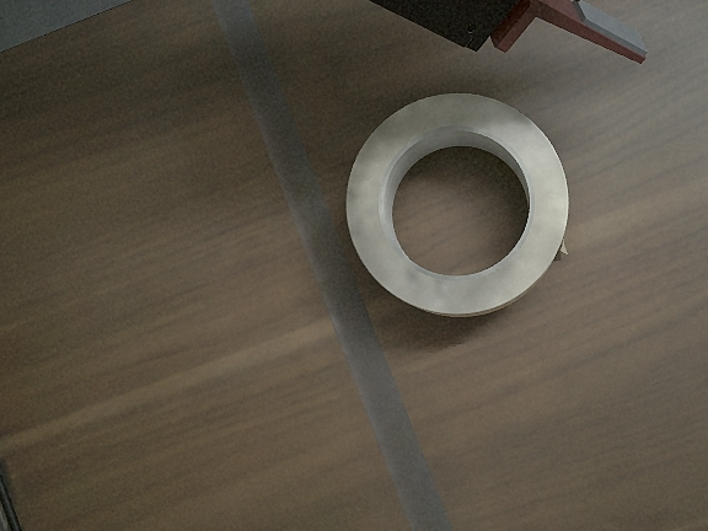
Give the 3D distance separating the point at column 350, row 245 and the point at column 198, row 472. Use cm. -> roughly 15 cm
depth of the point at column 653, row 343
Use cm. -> roughly 68 cm
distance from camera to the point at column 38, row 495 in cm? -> roughly 71 cm
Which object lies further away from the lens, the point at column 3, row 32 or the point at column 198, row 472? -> the point at column 3, row 32
